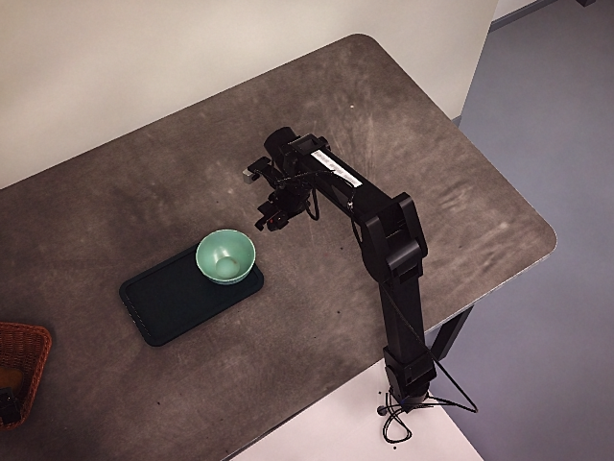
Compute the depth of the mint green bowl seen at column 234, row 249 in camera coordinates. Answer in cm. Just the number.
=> 146
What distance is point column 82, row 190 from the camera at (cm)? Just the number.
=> 155
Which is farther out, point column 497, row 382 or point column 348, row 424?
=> point column 497, row 382
